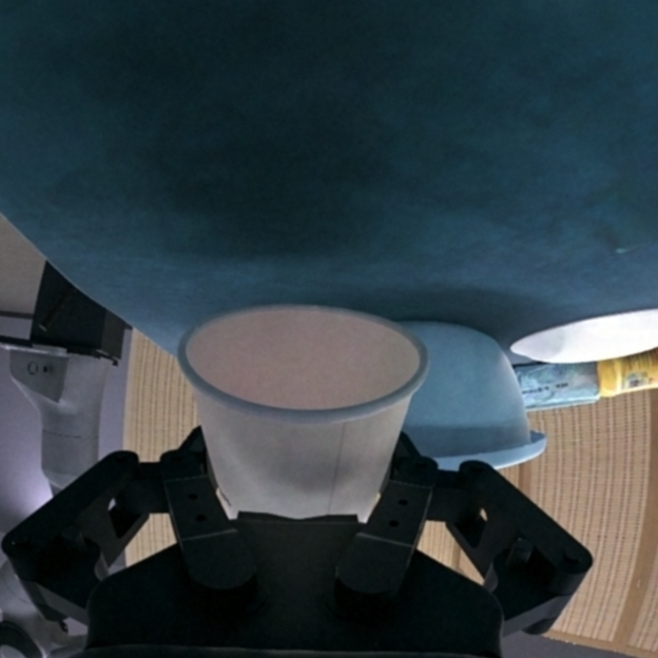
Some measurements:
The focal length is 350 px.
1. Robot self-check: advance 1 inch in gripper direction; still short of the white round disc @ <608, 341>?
yes
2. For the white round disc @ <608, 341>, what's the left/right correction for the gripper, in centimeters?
right by 25.0
